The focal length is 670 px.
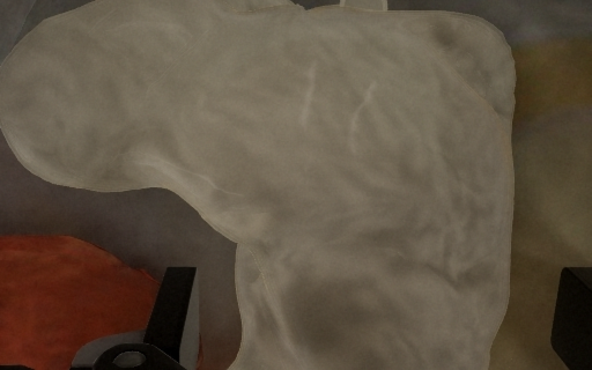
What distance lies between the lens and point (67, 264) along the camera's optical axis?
0.173 m

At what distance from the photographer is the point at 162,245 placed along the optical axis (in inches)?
8.14

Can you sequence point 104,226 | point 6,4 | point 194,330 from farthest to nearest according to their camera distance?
point 104,226
point 6,4
point 194,330

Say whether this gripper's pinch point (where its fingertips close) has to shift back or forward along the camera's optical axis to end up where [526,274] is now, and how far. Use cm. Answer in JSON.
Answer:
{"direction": "forward", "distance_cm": 4.6}

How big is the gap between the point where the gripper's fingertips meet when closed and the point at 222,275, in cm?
5.9

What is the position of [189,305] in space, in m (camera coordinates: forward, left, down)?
(0.134, 0.021, 0.024)

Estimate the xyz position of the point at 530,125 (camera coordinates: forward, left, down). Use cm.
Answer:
(19.4, -6.8, -1.7)

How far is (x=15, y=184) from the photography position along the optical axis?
0.677 ft

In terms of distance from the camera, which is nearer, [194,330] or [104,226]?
[194,330]

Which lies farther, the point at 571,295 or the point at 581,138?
the point at 581,138

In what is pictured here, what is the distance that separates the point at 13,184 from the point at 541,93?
0.523 ft

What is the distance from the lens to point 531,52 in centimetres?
18.4

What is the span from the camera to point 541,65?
186 mm

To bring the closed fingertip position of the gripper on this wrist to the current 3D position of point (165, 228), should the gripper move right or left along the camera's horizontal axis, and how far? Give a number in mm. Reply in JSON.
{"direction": "left", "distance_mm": 59}

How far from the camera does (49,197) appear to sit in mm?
208

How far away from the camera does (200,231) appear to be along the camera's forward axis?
0.208 meters

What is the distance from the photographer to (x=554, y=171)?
0.197m

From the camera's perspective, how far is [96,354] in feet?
0.394

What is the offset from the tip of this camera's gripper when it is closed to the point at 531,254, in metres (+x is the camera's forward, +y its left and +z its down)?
(0.039, -0.055, -0.003)

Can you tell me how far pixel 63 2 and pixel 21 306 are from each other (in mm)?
82

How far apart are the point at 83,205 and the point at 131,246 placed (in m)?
0.020

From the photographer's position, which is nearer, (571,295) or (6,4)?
(571,295)

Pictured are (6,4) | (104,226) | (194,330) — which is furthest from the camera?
(104,226)

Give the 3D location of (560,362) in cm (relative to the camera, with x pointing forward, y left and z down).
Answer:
(22.9, -9.0, 6.1)

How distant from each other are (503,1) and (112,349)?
0.436 ft

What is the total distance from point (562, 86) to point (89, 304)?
0.465 ft
